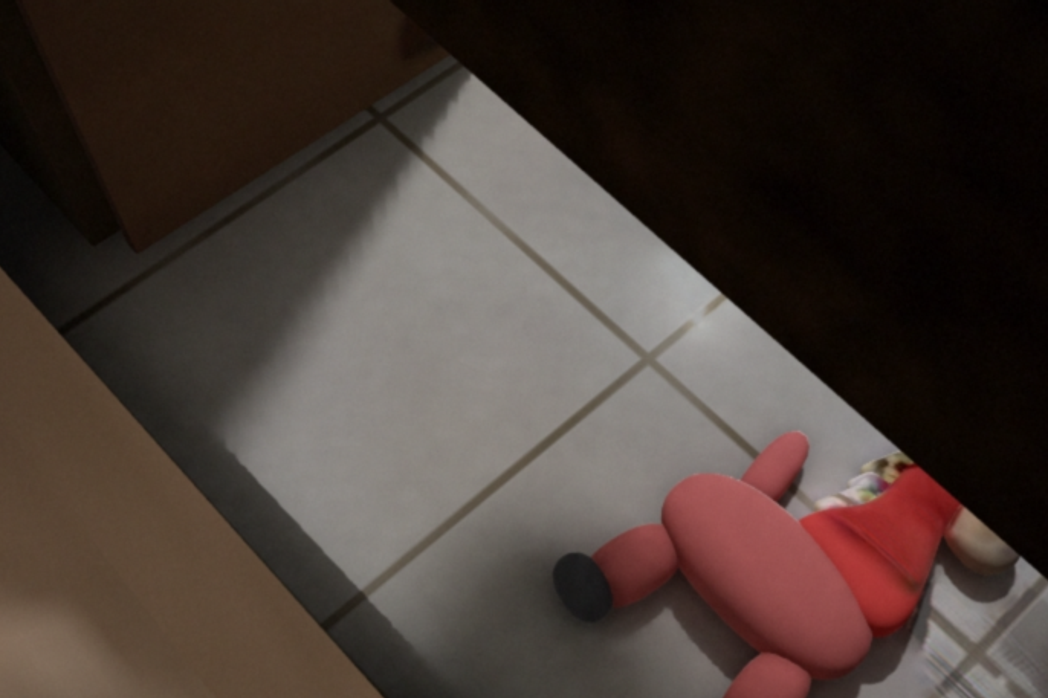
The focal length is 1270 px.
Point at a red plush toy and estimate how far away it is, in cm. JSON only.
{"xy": [816, 575], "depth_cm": 97.1}
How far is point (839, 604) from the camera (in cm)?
96.4
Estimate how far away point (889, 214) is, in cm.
41.6
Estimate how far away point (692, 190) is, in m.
0.498
